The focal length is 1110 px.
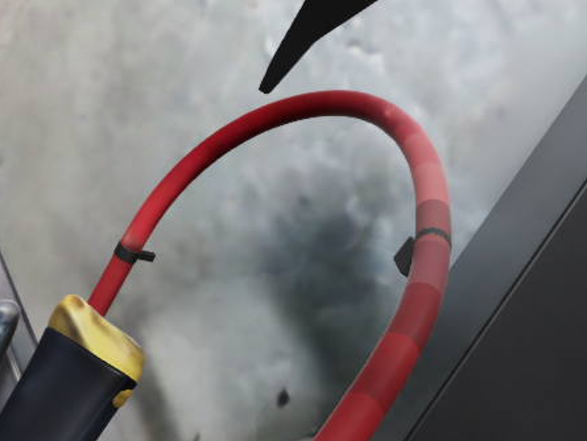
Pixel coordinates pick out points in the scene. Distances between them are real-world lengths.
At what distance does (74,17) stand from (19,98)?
81 millimetres

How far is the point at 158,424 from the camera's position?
2.934 feet

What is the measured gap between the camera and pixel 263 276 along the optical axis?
905mm

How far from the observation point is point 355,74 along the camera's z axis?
918 mm

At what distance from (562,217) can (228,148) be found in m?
0.240

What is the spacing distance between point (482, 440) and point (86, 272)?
14.47 inches

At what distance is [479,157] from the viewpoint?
36.31 inches

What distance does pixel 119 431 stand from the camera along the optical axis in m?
0.892

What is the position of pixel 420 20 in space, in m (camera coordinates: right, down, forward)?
(0.104, -0.165, 0.924)

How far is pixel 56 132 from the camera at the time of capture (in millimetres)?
898

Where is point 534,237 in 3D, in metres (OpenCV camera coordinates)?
(0.149, 0.010, 0.705)

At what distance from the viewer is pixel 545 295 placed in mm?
677

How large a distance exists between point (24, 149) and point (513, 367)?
17.25 inches

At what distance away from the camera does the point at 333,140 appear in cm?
91.4

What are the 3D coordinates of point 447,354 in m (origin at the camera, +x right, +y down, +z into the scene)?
(0.096, 0.083, 0.710)

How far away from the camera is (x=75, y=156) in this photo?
899 millimetres

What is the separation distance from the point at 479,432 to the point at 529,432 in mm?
29
